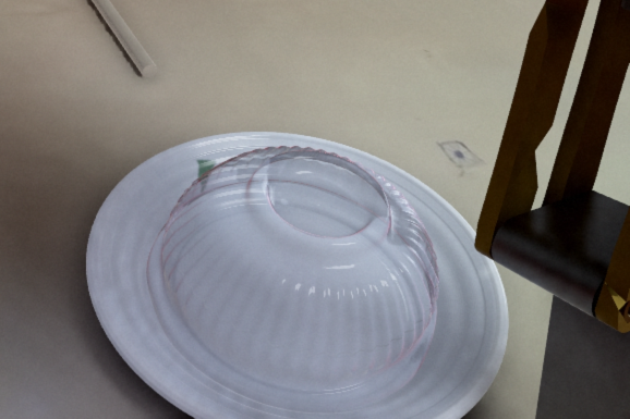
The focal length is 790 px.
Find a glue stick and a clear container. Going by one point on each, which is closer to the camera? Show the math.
Glue stick: pixel (132, 49), depth ≈ 33.4 cm
Clear container: pixel (245, 261), depth ≈ 21.5 cm
Depths: 21.5 < 33.4
Answer: clear container
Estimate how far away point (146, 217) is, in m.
0.26
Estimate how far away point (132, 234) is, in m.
0.25
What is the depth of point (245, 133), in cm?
29.0
